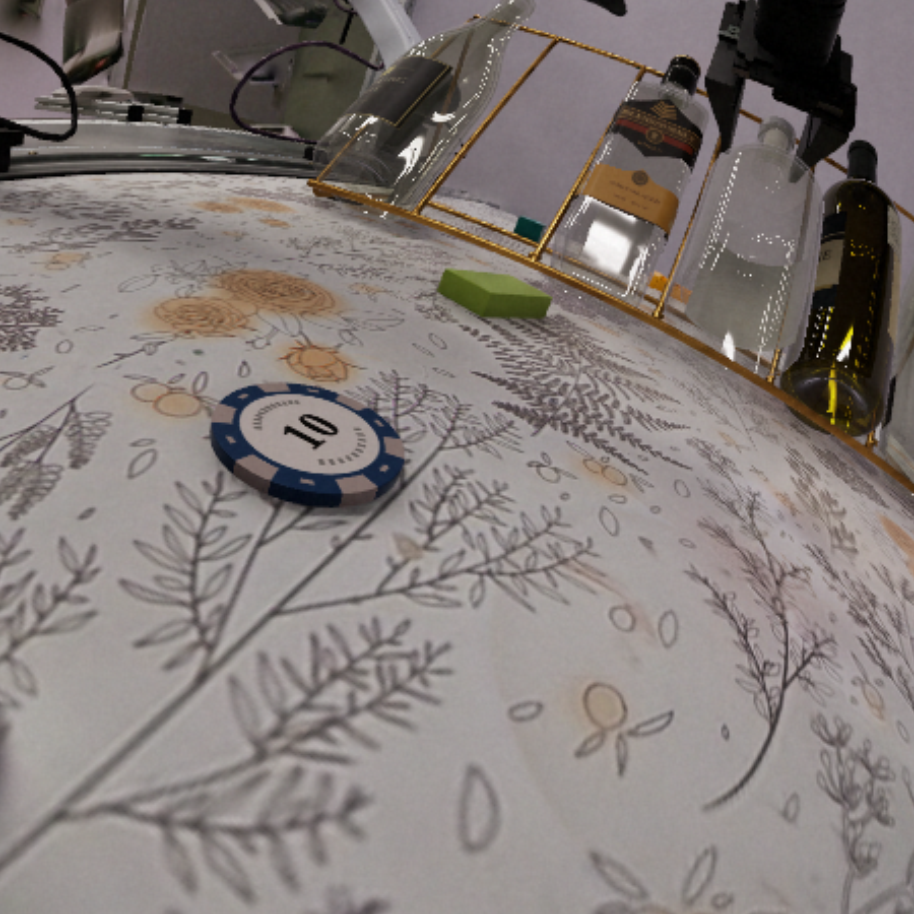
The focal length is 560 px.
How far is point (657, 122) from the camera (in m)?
0.296
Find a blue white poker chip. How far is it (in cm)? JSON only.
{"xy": [336, 441], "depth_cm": 10.8}
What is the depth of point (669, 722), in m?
0.076
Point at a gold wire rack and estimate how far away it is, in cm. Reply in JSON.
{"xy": [581, 285], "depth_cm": 31.2}
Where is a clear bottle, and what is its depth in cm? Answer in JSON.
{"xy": [770, 265], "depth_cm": 23.2}
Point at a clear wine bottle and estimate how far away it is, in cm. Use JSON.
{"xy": [372, 157], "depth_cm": 30.9}
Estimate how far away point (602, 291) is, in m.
0.309
